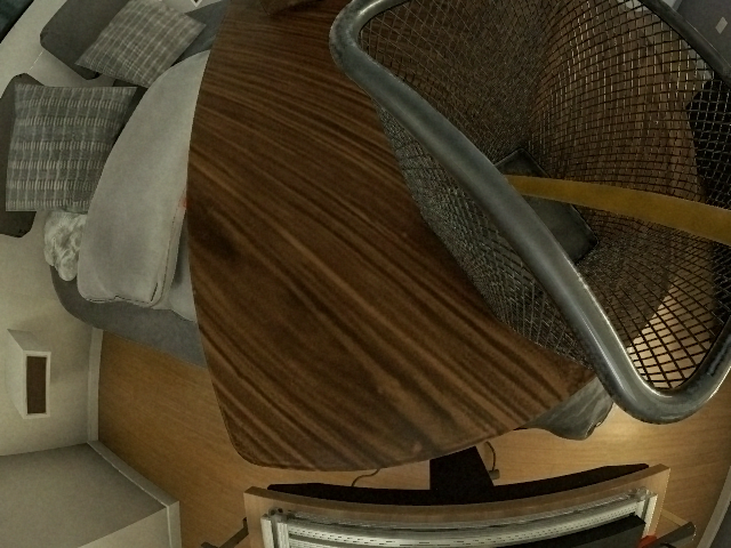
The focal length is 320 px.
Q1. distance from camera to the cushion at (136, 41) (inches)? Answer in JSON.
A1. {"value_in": 31.7}

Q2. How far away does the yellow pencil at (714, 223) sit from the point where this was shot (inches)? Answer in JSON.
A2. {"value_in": 1.4}

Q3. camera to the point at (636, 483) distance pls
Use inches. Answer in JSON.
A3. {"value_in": 9.7}

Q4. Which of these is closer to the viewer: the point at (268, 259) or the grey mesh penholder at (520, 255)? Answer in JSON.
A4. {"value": "grey mesh penholder at (520, 255)"}

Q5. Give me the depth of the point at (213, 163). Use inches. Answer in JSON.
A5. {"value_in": 7.2}

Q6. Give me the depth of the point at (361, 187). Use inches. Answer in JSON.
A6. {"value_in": 6.3}

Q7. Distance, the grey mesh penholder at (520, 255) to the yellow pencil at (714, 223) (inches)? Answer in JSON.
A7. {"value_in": 2.1}

